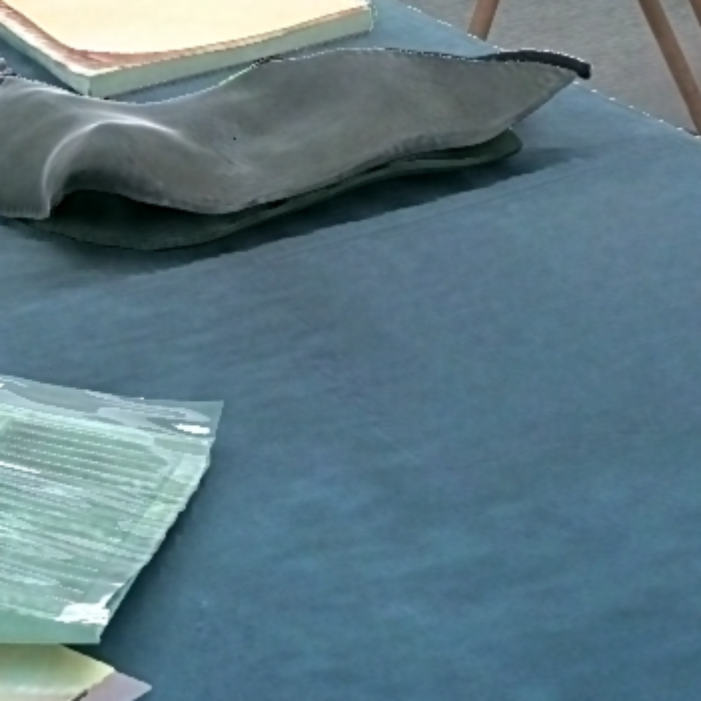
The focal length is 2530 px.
3D dist the gray cloth pouch seen at <56, 144> to point <260, 162> (millimeters) ... 83
the gray cloth pouch seen at <56, 144> range from camera (millimeters) ... 1015
larger camera distance point <120, 624> or point <380, 156> ... point <380, 156>
point <112, 198> z-depth (millimeters) ... 1022
real distance point <112, 198> to point <462, 616> (millimeters) ... 366
Distance (point <380, 156>, point <120, 624>) (millimeters) ... 323
